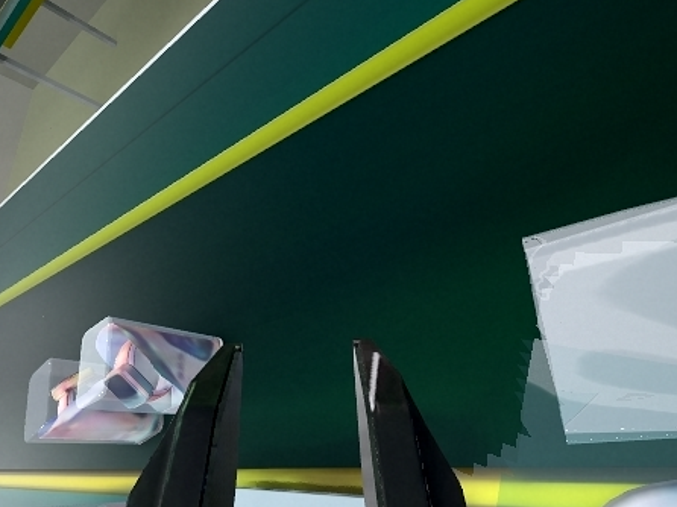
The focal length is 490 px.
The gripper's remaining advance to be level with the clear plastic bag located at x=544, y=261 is 15.4 centimeters.
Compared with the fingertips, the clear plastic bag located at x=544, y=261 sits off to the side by 15.1 centimeters right.
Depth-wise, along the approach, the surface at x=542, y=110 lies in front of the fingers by 25.1 centimeters.
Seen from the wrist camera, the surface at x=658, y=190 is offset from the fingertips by 20.6 centimeters right.
